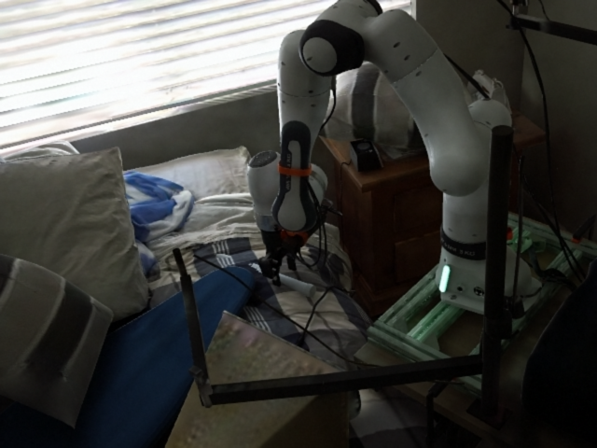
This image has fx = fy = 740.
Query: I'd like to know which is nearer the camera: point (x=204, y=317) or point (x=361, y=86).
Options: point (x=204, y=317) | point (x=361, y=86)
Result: point (x=204, y=317)
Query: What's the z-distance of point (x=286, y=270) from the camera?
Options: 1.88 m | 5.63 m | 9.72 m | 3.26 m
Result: 1.88 m
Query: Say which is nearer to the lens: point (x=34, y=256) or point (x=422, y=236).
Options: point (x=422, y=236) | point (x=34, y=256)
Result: point (x=34, y=256)
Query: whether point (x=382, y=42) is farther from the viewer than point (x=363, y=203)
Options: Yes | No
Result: No
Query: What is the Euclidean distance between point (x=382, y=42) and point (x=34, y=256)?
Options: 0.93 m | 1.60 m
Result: 0.93 m
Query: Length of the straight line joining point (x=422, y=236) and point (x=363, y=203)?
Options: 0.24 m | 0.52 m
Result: 0.24 m
